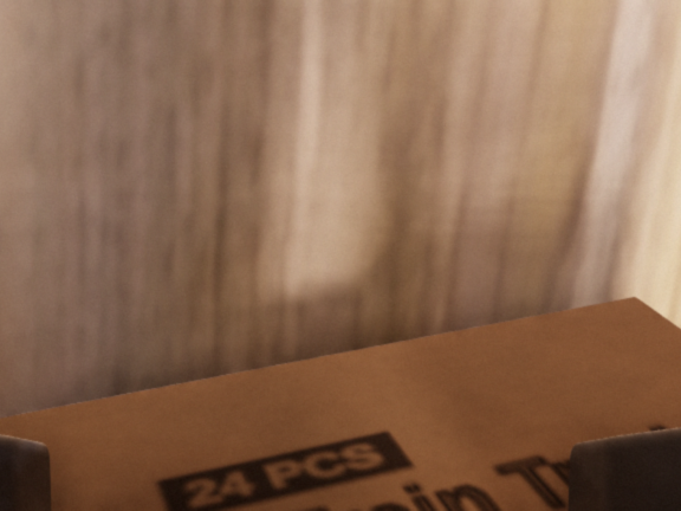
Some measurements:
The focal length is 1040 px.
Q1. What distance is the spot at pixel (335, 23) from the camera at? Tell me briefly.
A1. The distance between the lens and the spot at pixel (335, 23) is 17.3 centimeters.

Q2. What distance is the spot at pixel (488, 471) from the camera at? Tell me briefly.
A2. The distance between the lens and the spot at pixel (488, 471) is 13.4 centimeters.

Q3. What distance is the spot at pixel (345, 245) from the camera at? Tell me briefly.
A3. The distance between the lens and the spot at pixel (345, 245) is 18.7 centimeters.

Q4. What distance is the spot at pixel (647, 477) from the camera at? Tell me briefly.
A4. The distance between the lens and the spot at pixel (647, 477) is 9.9 centimeters.

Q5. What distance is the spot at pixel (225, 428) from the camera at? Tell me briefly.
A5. The distance between the lens and the spot at pixel (225, 428) is 14.2 centimeters.

